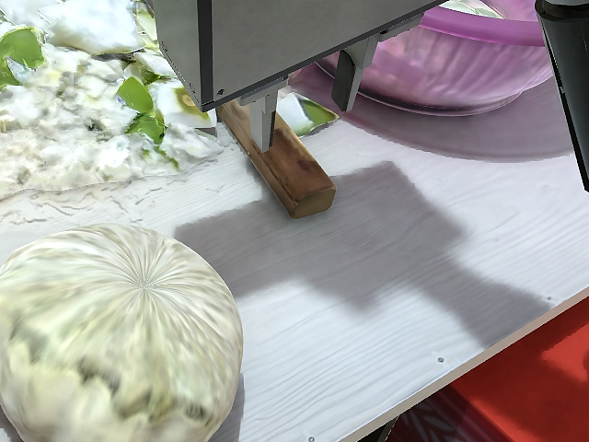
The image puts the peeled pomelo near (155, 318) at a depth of 35.5 cm.
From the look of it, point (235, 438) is 41.9 cm from the camera.
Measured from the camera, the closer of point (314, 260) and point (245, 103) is point (245, 103).
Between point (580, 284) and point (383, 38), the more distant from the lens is point (580, 284).
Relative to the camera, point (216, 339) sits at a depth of 37.0 cm.
